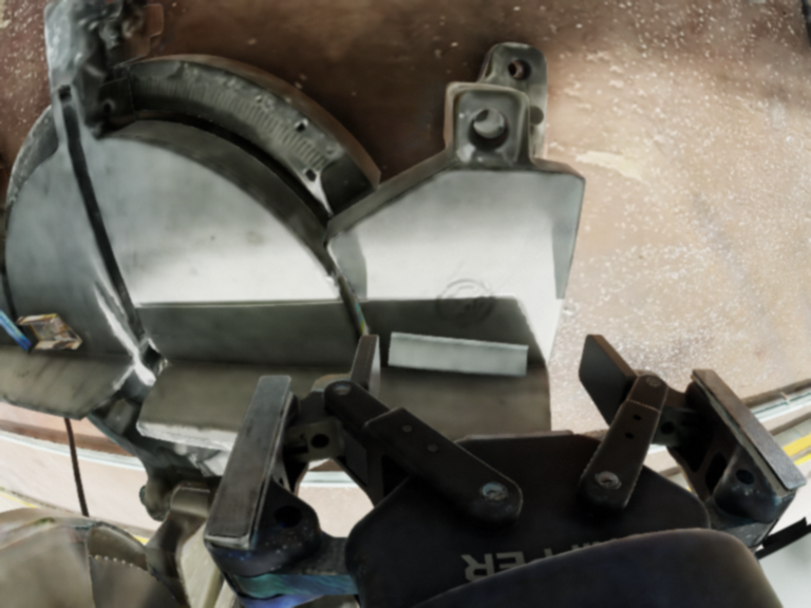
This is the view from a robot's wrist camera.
<question>Measured only along the gripper's pointing direction, how far away from the fingertips is pixel (x=42, y=307)? Use inches.</question>
<answer>0.4</answer>
<question>Measured only along the gripper's pointing direction, how far away from the fingertips is the black power cord? Use inches.</question>
<answer>2.7</answer>
<question>Measured only along the gripper's pointing direction, how far away from the fingertips is pixel (x=402, y=379)? Use inches.</question>
<answer>0.3</answer>
<question>Measured only along the gripper's pointing direction, how far away from the fingertips is pixel (x=415, y=321)? Use inches.</question>
<answer>0.4</answer>
<question>Align with the black power cord: left or right?</question>
<answer>left</answer>
<question>to point at pixel (x=402, y=379) how must the gripper move in left right and up down
Use inches.</question>
<answer>left by 1.3 / down by 1.0</answer>
<question>Is pixel (x=42, y=307) leftwards compared to the claw? Reply YES or NO.</question>
<answer>YES</answer>
<question>Report the horizontal and vertical correction that brings the gripper in line with pixel (x=415, y=321). Use inches.</question>
<answer>left by 1.1 / up by 0.2</answer>
